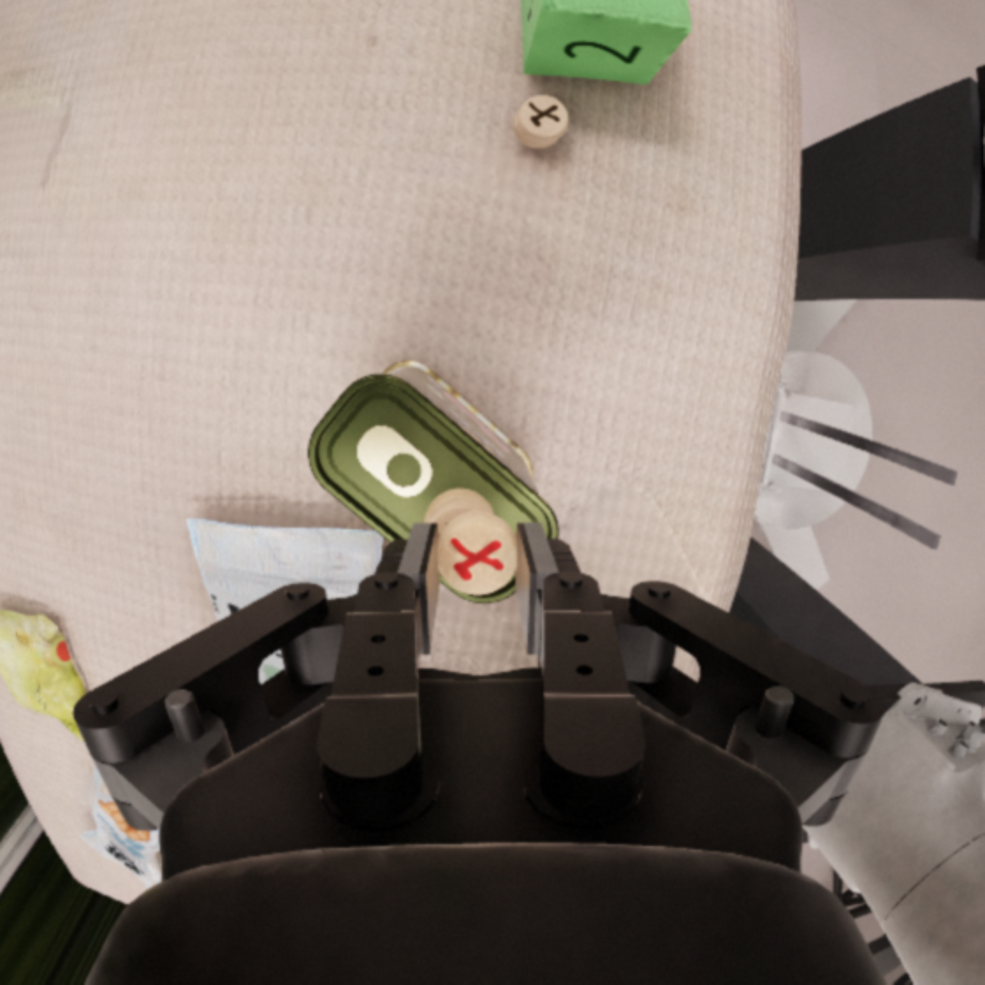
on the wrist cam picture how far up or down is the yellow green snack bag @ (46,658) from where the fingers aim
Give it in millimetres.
Offset is 143 millimeters down.
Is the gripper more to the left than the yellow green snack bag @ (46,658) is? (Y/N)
N
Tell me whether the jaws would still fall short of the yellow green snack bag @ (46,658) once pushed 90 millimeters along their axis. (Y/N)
Y
